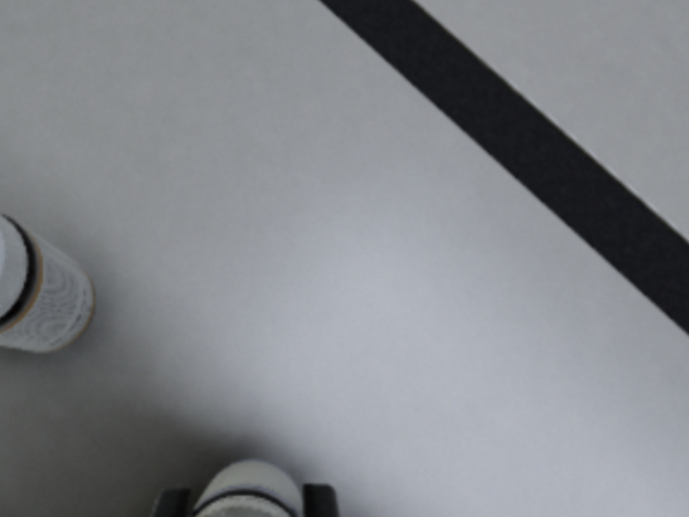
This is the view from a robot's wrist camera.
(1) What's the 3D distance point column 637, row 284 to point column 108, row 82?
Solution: ~15.0 centimeters
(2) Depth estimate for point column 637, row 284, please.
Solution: ~23.3 centimeters
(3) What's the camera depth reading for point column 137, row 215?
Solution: ~22.2 centimeters
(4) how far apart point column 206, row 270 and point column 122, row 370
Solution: ~3.2 centimeters
